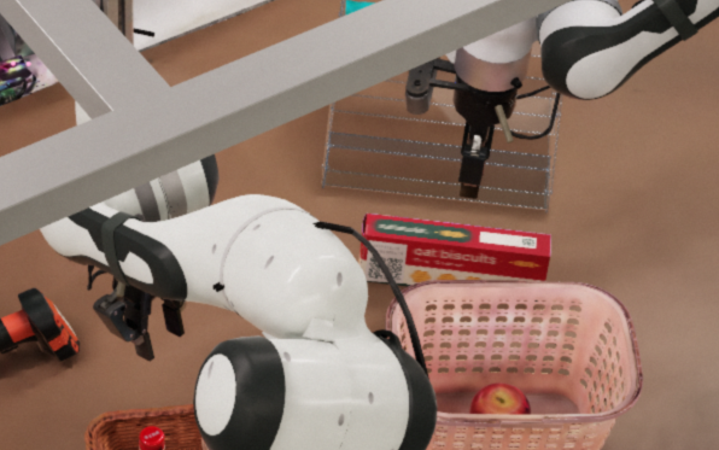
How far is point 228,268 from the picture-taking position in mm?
2028

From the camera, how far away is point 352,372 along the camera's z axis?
6.389 ft

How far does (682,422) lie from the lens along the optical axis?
2.85 m

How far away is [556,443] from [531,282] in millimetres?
203

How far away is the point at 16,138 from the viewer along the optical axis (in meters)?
3.10

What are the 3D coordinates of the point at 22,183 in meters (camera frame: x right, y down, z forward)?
(-0.202, -0.025, 1.376)

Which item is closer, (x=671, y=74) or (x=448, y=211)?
(x=448, y=211)

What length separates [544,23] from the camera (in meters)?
2.60

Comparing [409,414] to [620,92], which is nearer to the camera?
[409,414]

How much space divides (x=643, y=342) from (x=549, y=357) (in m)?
0.13

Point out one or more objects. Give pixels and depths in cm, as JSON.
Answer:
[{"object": "pink basket", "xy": [562, 416], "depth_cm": 260.3}]

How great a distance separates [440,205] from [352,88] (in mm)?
1589

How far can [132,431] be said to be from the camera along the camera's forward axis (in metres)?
2.72

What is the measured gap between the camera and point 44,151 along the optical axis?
1.40m

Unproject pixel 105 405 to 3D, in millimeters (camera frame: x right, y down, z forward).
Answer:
(-309, 220, 2800)

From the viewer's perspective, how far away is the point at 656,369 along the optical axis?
2.90 meters

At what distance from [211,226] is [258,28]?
125.6cm

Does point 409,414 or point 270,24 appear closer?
point 409,414
